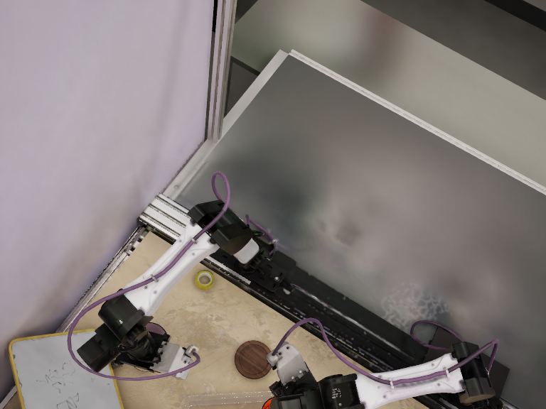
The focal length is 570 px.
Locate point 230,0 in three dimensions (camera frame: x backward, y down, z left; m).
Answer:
(-1.166, -0.415, 0.086)

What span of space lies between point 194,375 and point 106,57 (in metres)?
0.75

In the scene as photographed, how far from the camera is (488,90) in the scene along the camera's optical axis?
193.0cm

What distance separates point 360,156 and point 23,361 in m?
1.02

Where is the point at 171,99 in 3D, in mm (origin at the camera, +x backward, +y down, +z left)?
(-1277, -233, 225)

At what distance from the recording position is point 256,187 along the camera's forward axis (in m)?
1.58

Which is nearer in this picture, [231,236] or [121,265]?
[231,236]

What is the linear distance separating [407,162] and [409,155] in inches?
1.21

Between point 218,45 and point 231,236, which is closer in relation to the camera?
point 231,236

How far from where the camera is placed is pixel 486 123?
1.86 meters

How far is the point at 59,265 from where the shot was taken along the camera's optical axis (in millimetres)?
1195

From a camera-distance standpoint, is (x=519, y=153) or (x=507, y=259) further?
(x=519, y=153)

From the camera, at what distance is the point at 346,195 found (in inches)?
63.24

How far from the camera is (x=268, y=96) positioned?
173.0 centimetres

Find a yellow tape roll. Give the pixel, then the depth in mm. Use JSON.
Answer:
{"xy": [201, 286], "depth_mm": 1409}

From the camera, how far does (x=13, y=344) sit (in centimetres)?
116.7

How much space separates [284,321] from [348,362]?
435mm

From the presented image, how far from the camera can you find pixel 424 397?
1.39 meters
